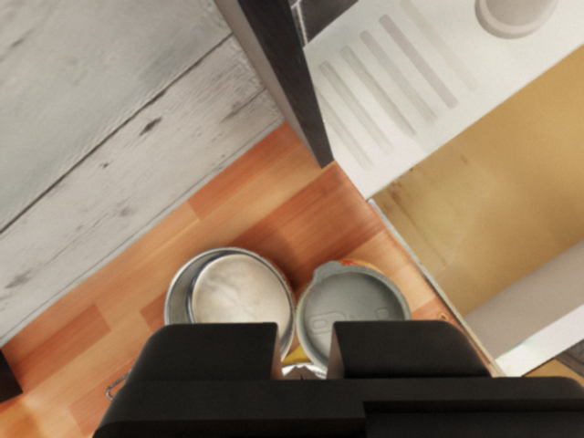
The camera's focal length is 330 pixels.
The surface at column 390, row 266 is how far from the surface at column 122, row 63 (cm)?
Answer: 19.9 cm
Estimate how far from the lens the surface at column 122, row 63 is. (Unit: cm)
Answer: 11.5 cm
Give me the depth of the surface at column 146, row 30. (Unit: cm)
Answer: 10.9 cm
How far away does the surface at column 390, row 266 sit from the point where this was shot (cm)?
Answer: 23.8 cm
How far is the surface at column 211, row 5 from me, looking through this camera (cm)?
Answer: 11.6 cm
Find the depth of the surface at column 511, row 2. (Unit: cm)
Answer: 20.3 cm
